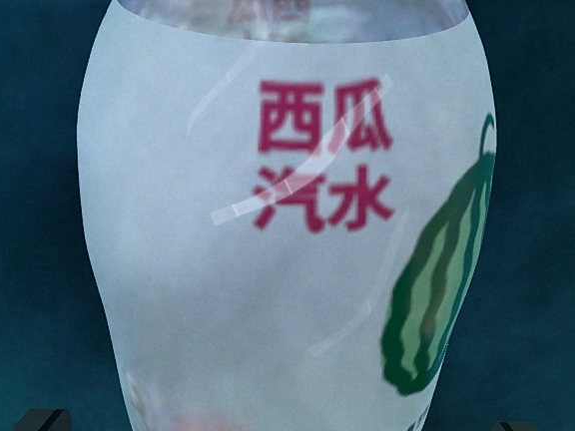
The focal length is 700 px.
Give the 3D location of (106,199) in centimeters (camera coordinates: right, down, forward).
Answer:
(-2.5, -0.2, 9.6)

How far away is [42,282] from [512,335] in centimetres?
12.3

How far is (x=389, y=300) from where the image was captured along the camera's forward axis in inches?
3.70

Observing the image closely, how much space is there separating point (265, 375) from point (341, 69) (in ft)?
0.144

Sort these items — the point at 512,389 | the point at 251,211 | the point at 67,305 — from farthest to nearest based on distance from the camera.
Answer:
1. the point at 512,389
2. the point at 67,305
3. the point at 251,211

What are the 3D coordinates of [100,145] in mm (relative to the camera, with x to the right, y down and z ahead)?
(-25, -9, 94)

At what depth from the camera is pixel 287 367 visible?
0.317ft

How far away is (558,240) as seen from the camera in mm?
176

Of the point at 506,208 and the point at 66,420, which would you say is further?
the point at 506,208

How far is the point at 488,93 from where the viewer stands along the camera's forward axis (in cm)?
10.0

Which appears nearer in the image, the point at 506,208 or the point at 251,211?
the point at 251,211

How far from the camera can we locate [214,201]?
85mm

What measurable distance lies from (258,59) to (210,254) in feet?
0.083

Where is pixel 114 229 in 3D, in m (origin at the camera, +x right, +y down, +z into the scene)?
(-0.024, 0.002, 0.097)

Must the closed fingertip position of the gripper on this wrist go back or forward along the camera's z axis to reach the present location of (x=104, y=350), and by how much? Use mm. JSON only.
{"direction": "forward", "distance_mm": 22}

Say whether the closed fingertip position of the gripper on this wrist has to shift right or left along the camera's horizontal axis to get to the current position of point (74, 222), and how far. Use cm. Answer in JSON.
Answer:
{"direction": "left", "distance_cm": 4.5}

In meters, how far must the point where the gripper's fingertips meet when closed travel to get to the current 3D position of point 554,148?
0.092

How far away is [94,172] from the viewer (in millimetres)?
97

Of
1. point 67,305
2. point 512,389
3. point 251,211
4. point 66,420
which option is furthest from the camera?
point 512,389

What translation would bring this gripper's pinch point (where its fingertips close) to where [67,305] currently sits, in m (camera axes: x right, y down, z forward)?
(-0.050, -0.028, 0.014)

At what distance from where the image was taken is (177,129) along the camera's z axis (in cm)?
8.5

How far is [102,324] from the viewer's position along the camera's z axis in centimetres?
16.6

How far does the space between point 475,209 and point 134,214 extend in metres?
0.048

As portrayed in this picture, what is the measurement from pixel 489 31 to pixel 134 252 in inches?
3.62

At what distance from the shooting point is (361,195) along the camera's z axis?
85 mm

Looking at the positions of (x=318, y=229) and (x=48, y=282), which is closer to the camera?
(x=318, y=229)

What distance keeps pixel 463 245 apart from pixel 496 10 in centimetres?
6.6
